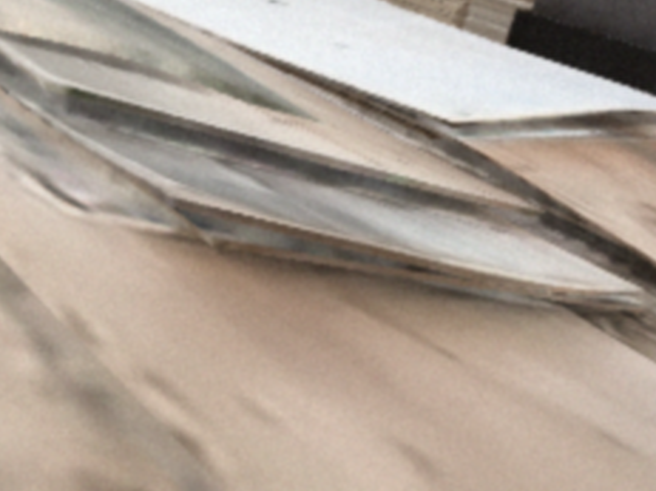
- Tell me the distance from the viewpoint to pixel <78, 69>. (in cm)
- 15.0 centimeters.
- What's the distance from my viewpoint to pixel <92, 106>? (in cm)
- 15.7 centimeters.
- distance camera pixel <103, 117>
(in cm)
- 15.2 centimeters.
